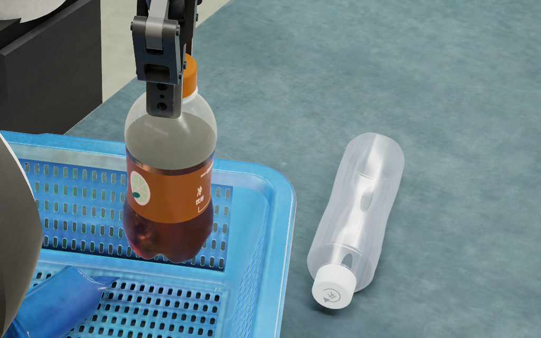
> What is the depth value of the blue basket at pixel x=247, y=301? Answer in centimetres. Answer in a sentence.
The blue basket at pixel x=247, y=301 sits about 89.7cm away.
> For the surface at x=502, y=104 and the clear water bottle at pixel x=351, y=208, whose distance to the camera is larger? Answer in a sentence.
My answer is the surface at x=502, y=104.
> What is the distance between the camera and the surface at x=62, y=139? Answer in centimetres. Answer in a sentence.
That's 94.2cm.
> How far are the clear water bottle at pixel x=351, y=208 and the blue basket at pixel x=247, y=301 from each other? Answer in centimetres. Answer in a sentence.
I'd say 13.6cm.
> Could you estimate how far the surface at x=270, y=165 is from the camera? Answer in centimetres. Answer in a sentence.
It's 109.5cm away.
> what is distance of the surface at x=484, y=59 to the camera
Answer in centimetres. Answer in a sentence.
The camera is 123.9cm from the surface at x=484, y=59.
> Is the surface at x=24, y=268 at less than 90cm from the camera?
yes
